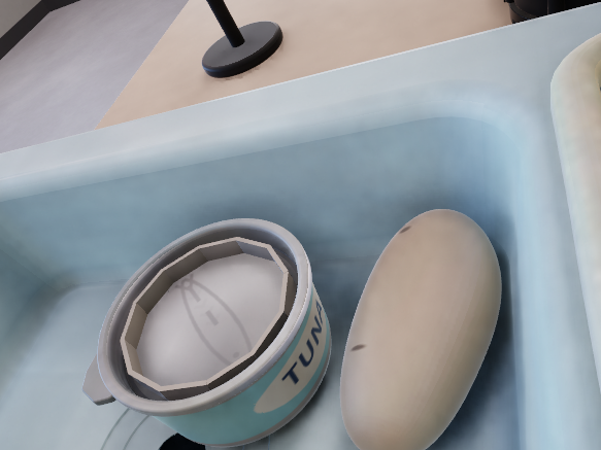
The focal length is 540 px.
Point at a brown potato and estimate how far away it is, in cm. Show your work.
Location: (447, 267)
Endpoints: (355, 310), (482, 361)
Size in the image = sqrt((482 - 355)**2 + (361 - 310)**2) = 137 px
Physical size ~ 3.2 cm
Depth = focal length * physical size / size in the image = 540 * 3.2 / 137 = 12.6 cm
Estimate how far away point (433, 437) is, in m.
0.120
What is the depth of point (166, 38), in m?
0.556
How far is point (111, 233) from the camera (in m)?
0.210
